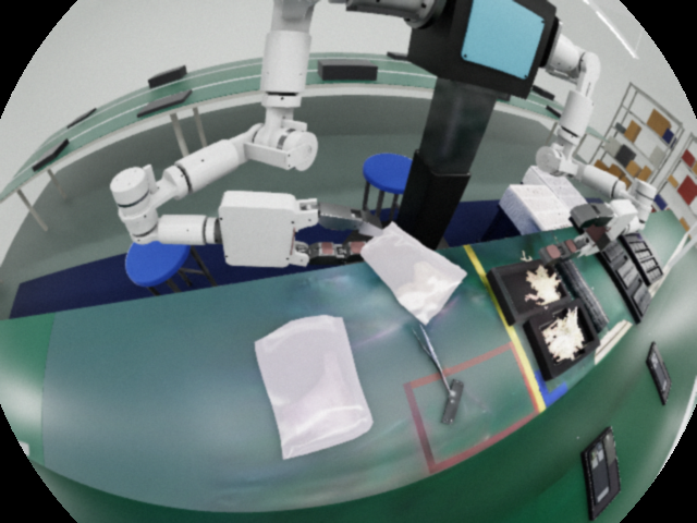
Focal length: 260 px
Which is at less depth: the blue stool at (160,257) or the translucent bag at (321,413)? translucent bag
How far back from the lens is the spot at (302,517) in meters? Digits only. 0.236
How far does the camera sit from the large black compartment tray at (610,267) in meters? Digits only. 0.521
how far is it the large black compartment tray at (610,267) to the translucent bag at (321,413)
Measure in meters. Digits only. 0.909
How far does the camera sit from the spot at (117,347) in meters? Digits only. 0.341
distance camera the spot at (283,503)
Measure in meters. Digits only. 0.243
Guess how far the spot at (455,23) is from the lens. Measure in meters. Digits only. 0.309
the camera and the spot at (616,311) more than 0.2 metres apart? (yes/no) Yes
